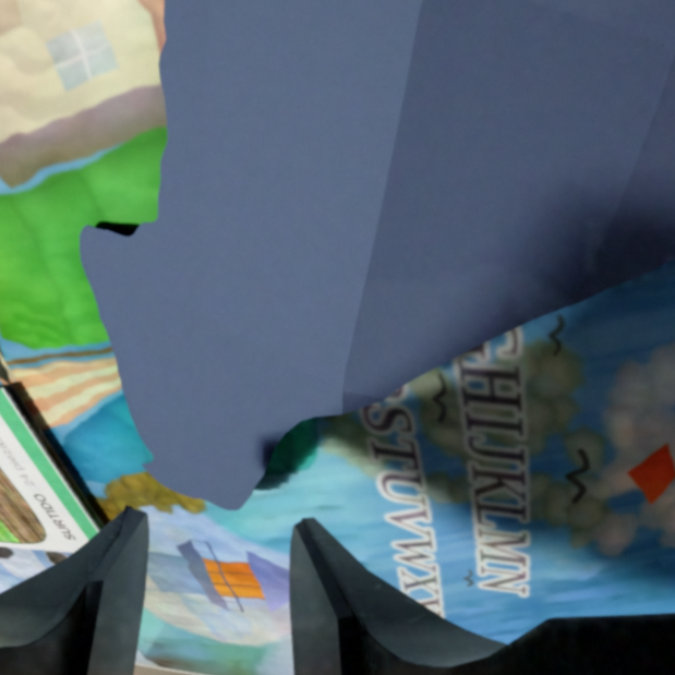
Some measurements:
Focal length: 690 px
> What depth would a depth sensor at the camera report for the spot at (68, 540) in centimetres? No need to be exact. Format: JSON
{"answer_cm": 25}
> Depth-wise, the spot at (230, 522) or the spot at (163, 119): which comes first? Format: JSON
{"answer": "spot at (163, 119)"}
> Depth estimate for the spot at (29, 382), please. (in centimetres) No need to be exact. Format: JSON
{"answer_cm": 21}
> From the camera's point of view, is the spot at (505, 636) or the spot at (487, 651) farther away? Format: JSON
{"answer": "spot at (505, 636)"}
> Would you say the spot at (622, 92) lies more than 20 centimeters from where the camera is? Format: JSON
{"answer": false}
